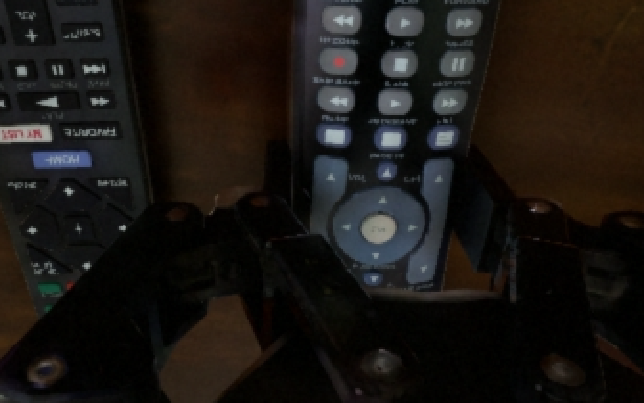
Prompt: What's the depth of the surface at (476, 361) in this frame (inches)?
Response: The surface at (476, 361) has a depth from the camera of 3.5 in.

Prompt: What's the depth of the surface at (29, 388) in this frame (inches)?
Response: The surface at (29, 388) has a depth from the camera of 3.0 in.

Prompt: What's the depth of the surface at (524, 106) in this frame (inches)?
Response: The surface at (524, 106) has a depth from the camera of 7.2 in.

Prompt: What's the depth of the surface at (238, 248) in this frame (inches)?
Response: The surface at (238, 248) has a depth from the camera of 4.9 in.

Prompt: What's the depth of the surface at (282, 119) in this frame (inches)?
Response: The surface at (282, 119) has a depth from the camera of 6.9 in.

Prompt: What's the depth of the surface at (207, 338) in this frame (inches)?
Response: The surface at (207, 338) has a depth from the camera of 8.5 in.

